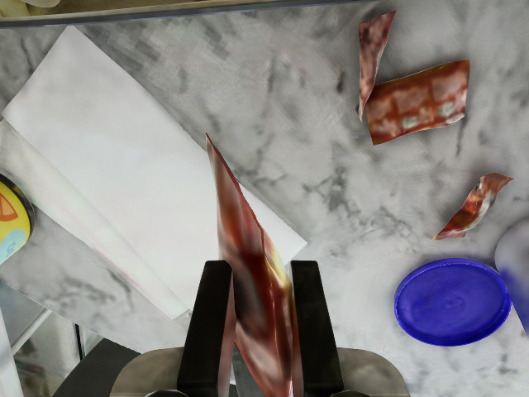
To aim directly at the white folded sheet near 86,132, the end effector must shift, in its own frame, down.
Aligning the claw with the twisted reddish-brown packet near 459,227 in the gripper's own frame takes 13 cm to the right and 7 cm down.
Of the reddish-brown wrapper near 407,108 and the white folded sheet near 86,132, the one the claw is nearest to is the reddish-brown wrapper.
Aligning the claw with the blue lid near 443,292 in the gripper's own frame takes 14 cm to the right and 14 cm down.
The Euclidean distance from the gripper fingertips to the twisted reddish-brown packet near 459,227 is 20 cm.
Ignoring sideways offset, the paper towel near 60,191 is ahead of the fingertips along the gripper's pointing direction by 20 cm.
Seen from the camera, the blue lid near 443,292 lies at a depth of 30 cm.
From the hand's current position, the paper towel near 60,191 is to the left.
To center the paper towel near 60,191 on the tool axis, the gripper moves 17 cm to the left and 7 cm down.
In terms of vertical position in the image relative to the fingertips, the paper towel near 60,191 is further up.
